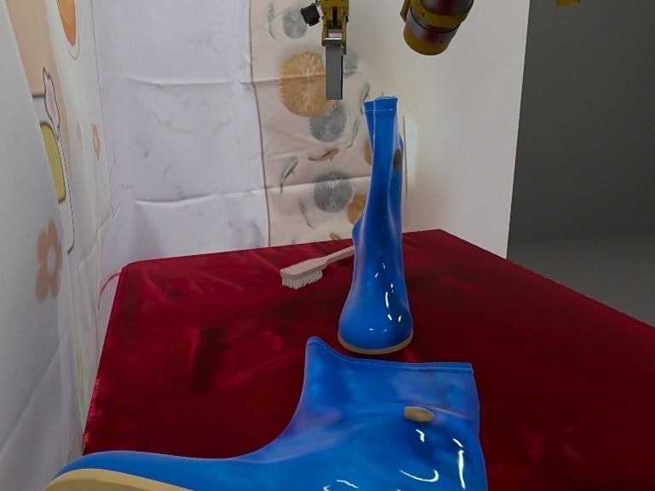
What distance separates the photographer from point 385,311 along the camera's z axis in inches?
21.45

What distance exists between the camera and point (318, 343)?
0.507 metres

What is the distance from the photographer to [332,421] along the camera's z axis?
0.360 metres

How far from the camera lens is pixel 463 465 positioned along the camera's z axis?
1.021ft

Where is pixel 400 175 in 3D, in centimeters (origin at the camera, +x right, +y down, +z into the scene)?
(9.5, -9.2, 66.3)

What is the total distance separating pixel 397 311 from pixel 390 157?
17.3cm

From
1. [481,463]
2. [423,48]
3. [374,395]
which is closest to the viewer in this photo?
[481,463]

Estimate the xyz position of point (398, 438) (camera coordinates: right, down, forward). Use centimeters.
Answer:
(4.5, 12.1, 31.8)

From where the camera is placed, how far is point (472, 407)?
42.9cm

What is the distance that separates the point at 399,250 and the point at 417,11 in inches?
13.23

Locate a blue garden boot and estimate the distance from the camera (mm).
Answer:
[366,324], 527 mm

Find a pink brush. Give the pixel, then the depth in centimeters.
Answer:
(296,272), 73.7 centimeters

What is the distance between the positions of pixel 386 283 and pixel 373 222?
0.072 m

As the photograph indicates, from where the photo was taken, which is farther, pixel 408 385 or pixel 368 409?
pixel 408 385

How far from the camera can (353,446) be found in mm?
308

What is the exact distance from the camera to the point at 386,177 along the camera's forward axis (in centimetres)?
58.0

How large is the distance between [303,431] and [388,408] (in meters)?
0.072

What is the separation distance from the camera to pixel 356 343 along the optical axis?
20.72 inches

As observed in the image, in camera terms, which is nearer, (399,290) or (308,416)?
(308,416)
